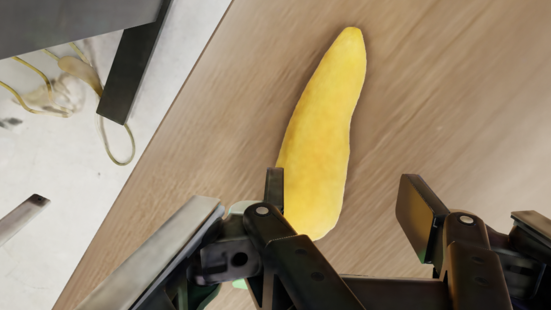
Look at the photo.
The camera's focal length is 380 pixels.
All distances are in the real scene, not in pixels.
Compute the norm of the vector from the point at column 139, row 47 to the point at column 269, row 85. A rough figure will do.
=> 73 centimetres
What distance separates the point at column 510, row 72 from the point at column 454, row 88? A rough figure will do.
=> 3 centimetres
Tell me how far it is between the point at column 59, row 277 and the point at column 62, row 185. A rough figure will do.
=> 34 centimetres
Which is farther out, the point at column 269, row 85 or the point at column 62, row 185?
=> The point at column 62, row 185
